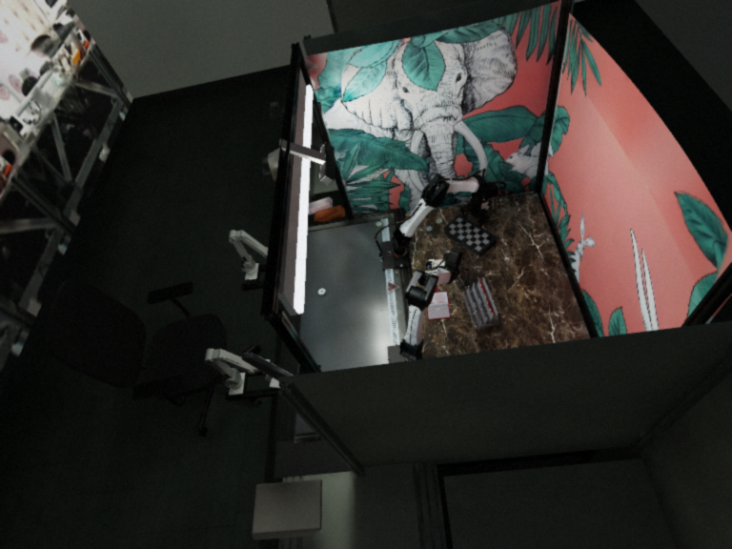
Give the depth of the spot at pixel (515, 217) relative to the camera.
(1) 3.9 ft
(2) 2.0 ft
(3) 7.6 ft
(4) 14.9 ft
(3) 7.6 ft
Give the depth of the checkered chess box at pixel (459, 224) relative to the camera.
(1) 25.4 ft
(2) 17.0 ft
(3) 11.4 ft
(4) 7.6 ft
(4) 7.6 ft
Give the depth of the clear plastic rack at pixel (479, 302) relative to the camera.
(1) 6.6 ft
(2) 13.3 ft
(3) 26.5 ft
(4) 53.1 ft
(1) 6.6 ft
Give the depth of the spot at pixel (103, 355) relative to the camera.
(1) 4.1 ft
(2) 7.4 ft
(2) 7.4 ft
